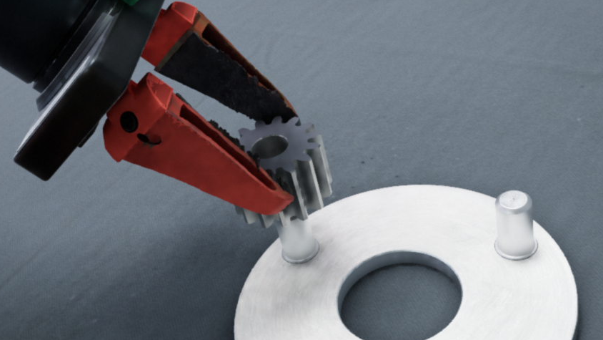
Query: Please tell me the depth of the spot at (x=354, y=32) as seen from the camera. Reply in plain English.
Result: 0.505 meters from the camera.
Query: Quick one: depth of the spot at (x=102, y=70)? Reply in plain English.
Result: About 0.227 meters.
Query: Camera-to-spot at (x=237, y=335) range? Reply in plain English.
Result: 0.312 meters from the camera.
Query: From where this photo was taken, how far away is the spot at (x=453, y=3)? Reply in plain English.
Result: Maybe 0.508 meters.
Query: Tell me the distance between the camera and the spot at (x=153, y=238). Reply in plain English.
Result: Roughly 0.384 meters from the viewpoint.
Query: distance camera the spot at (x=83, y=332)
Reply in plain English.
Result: The camera is 0.344 meters from the spot at (x=83, y=332).
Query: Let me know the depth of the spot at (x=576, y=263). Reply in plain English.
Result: About 0.313 meters.
